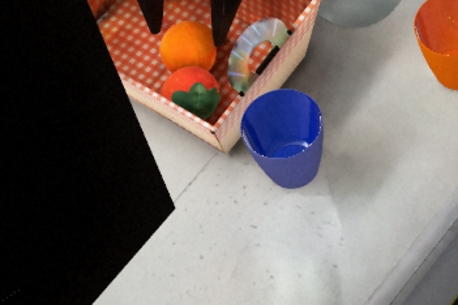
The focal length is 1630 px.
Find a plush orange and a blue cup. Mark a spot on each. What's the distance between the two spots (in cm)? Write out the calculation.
Plush orange: pixel (176, 52), depth: about 160.8 cm
Blue cup: pixel (279, 127), depth: about 156.8 cm
Offset across the image: about 12.4 cm
Depth offset = 160.8 - 156.8 = 4.0 cm
Straight-line distance = sqrt(offset across the image^2 + depth offset^2) = sqrt(12.4^2 + 4.0^2) = 13.0 cm
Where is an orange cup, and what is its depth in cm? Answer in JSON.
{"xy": [445, 34], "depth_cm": 160.2}
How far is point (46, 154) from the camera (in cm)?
85.4
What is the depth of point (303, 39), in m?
1.60
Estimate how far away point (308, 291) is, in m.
1.50
